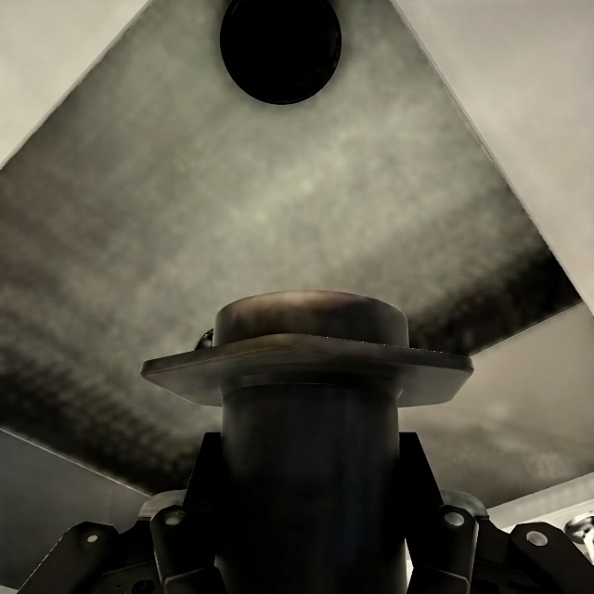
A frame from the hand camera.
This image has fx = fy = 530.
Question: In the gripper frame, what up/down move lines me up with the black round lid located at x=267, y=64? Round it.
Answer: up 0.14 m

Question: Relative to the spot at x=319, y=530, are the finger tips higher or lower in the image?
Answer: higher

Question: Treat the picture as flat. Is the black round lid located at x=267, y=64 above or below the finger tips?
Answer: above

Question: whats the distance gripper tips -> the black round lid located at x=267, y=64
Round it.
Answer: around 0.25 m

